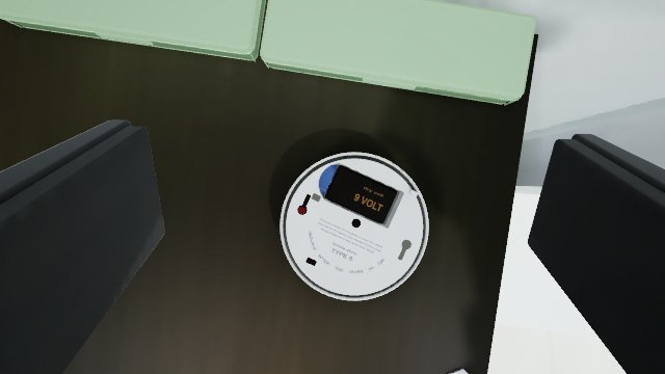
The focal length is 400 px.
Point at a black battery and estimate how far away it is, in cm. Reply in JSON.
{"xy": [360, 201], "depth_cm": 27.5}
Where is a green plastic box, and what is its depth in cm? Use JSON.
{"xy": [350, 35], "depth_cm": 27.7}
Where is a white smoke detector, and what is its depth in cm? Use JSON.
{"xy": [315, 248], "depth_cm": 27.4}
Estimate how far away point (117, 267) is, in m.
0.063
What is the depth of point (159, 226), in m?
0.078
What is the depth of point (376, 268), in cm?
27.4
